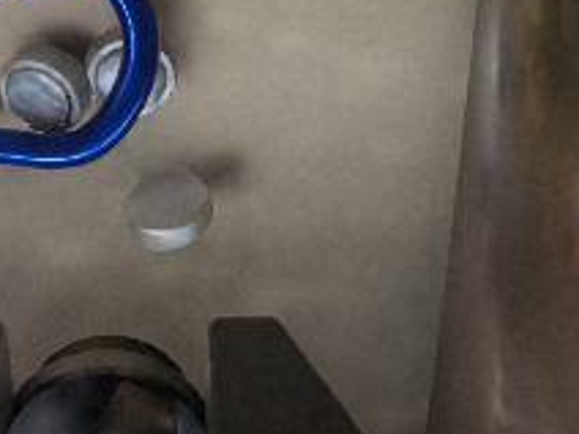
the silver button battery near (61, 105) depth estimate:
12.6 centimetres.
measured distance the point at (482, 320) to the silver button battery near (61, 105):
4.6 centimetres.
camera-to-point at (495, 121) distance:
12.6 centimetres.
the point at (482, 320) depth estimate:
13.6 centimetres.
